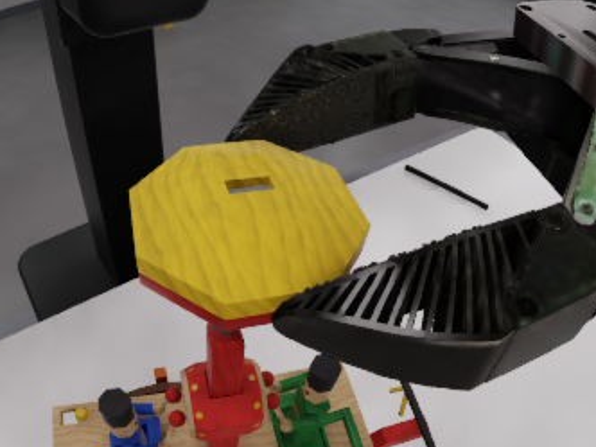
closer one (the canopy near column 266, row 237, the green drummer near column 309, row 419): The canopy.
camera distance pixel column 142, row 422 minus the drum near column 216, row 411: 0.056 metres.
pixel column 36, row 234 distance from lens: 1.540 metres.
estimated depth of the red bent bar near column 417, row 424: 0.332 metres.
